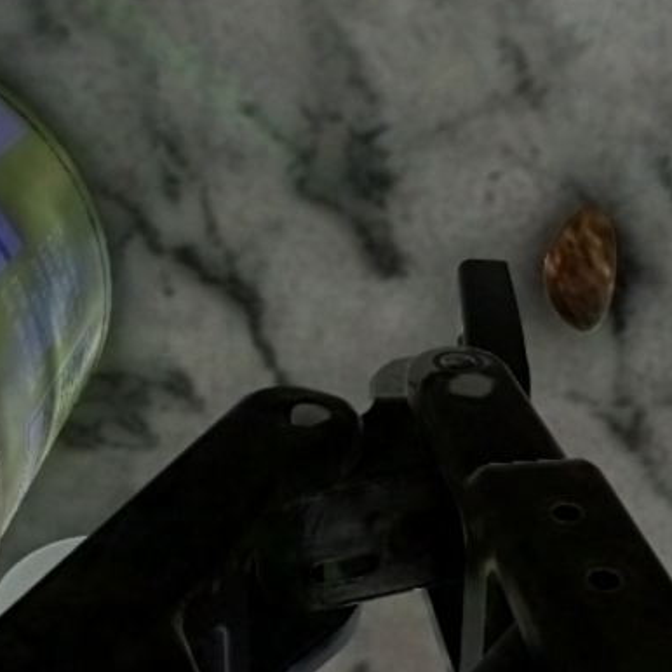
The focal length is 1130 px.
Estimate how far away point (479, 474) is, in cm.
10.1
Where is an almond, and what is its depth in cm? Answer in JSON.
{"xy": [570, 258], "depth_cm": 18.0}
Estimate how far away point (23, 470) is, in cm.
15.0
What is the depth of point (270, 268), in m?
0.189
